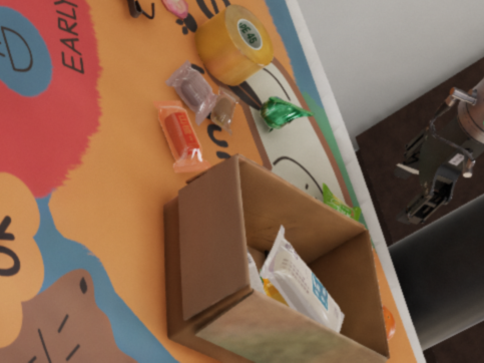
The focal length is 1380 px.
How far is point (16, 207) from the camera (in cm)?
115.0
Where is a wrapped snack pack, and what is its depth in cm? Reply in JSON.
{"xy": [288, 266], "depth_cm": 124.7}
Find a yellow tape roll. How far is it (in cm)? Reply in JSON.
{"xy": [250, 48], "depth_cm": 147.7}
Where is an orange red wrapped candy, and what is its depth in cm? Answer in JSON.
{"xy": [167, 111], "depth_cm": 135.5}
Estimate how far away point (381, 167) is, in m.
3.02
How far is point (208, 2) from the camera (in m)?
1.55
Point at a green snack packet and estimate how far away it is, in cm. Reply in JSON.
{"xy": [270, 111], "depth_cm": 149.2}
